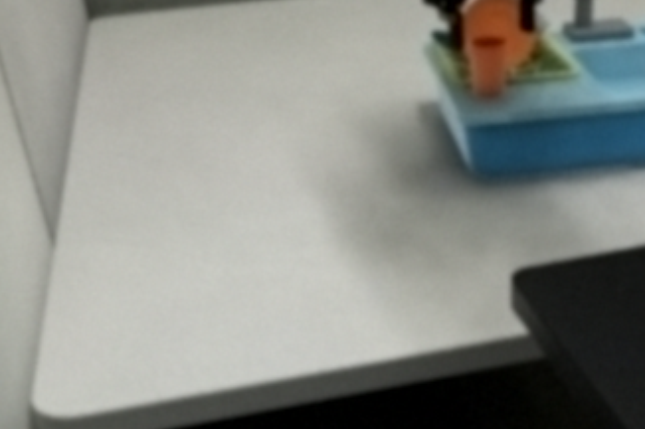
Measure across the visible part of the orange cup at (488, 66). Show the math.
Actual size ≈ 6.9 cm
Endpoints: (488, 36), (488, 98)
Size in pixels = 98 − 36 = 62 px
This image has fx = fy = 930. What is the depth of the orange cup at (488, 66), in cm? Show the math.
Distance = focal length × actual size ÷ size in pixels = 930 × 6.9 ÷ 62 = 103.5 cm
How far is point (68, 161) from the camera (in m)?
1.126
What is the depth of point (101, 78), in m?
1.394
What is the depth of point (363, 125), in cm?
118.3
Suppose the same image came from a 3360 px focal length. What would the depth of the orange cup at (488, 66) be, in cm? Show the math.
Distance = focal length × actual size ÷ size in pixels = 3360 × 6.9 ÷ 62 = 373.9 cm
